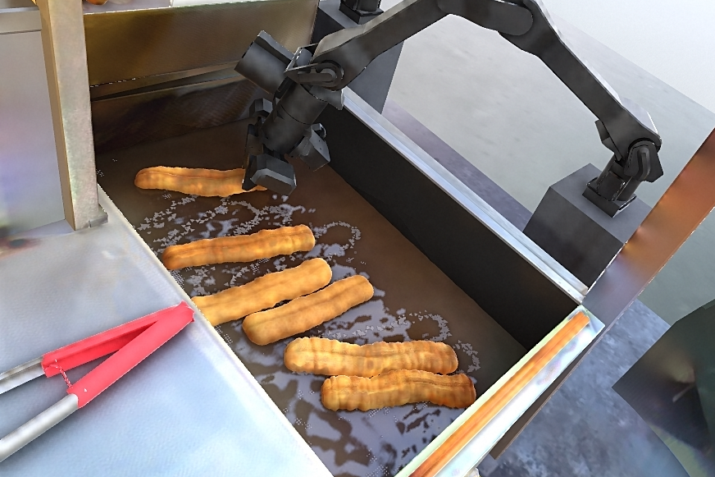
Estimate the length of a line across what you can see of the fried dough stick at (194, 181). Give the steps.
Actual size: about 15.3 cm
Edge pixels: (135, 179), (242, 183)
Apparent size = sqrt((242 - 135)^2 + (183 - 179)^2) = 107 px
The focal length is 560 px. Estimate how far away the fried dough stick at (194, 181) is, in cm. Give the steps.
Distance = focal length * actual size / apparent size = 560 * 15.3 / 107 = 80.1 cm
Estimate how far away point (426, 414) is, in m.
0.710
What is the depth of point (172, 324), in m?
0.517
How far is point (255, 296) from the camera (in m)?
0.742
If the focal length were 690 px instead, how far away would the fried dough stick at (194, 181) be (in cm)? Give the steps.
Distance = focal length * actual size / apparent size = 690 * 15.3 / 107 = 98.7 cm
